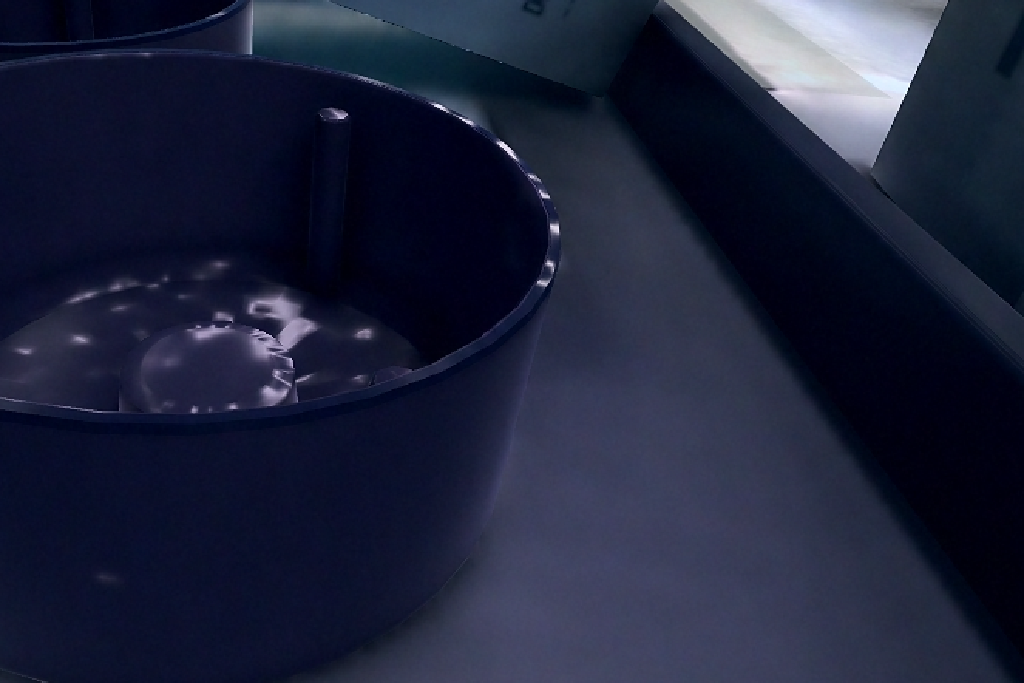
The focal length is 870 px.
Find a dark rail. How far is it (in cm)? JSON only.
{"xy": [862, 302], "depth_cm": 15.4}
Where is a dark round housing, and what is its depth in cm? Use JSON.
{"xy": [278, 349], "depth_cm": 13.0}
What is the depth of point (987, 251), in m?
0.173
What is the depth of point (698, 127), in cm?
21.6
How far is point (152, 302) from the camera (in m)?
0.152
